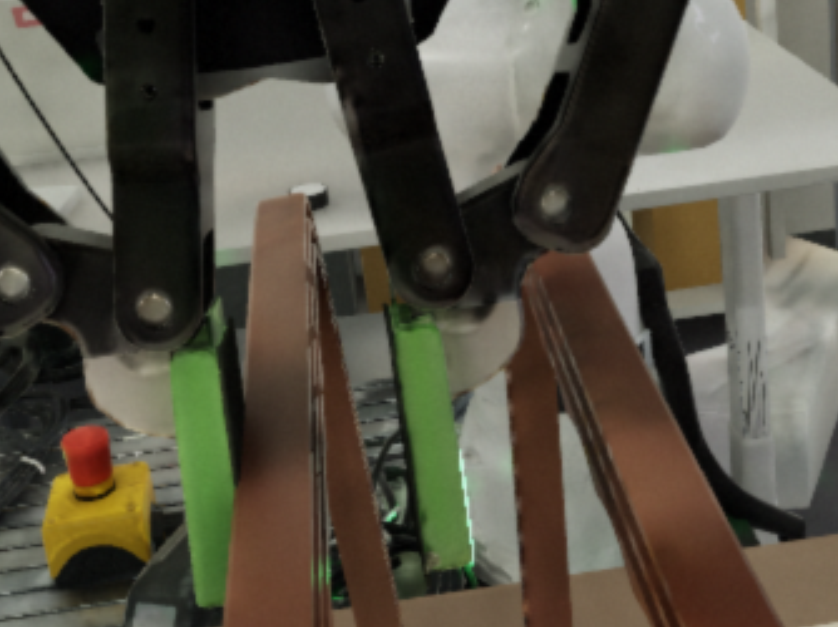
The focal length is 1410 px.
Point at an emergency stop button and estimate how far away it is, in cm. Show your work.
Position in the image: (116, 512)
Edges: (49, 569), (138, 461)
Size in the image = sqrt((138 - 49)^2 + (569 - 461)^2) = 140 px
Physical size: about 10.1 cm
Distance = focal length * physical size / size in the image = 1410 * 10.1 / 140 = 101.7 cm
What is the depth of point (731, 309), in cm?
172.1
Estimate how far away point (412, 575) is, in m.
0.969
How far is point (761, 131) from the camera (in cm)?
141.5
